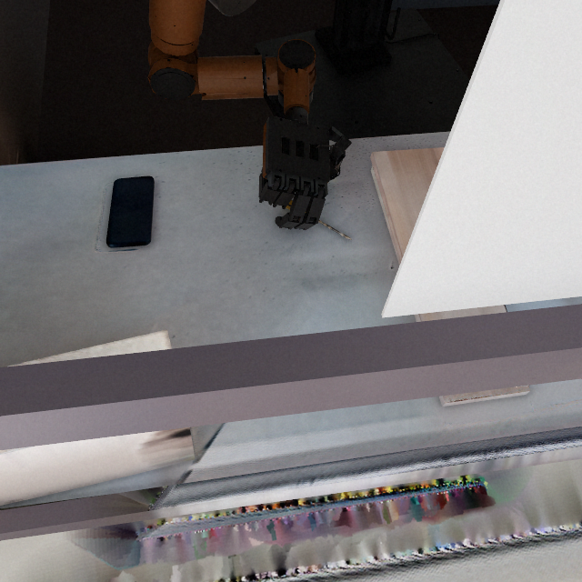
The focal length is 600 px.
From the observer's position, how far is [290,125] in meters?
1.15

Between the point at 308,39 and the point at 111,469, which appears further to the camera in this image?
the point at 308,39

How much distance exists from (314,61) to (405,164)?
0.924 ft

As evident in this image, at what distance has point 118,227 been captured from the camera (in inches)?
47.64

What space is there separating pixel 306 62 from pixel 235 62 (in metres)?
0.15

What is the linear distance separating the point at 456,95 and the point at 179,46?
0.85 meters

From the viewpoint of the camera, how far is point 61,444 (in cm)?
78.9

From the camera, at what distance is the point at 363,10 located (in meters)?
1.65

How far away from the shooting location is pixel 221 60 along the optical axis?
1234mm

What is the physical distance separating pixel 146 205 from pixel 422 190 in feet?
1.87

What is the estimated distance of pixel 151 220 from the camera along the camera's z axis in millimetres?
1223

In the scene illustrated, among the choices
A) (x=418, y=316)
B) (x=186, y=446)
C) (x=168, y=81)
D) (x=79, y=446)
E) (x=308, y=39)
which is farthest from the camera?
(x=308, y=39)

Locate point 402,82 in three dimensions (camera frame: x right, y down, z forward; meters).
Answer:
(0.318, -0.596, 1.712)

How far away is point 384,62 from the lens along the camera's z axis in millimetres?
1738

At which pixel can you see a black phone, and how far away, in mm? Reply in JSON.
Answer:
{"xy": [125, 197], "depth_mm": 1248}

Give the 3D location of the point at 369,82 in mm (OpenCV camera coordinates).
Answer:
(224, -594, 1706)

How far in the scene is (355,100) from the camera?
5.470ft

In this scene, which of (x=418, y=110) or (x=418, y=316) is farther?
(x=418, y=110)
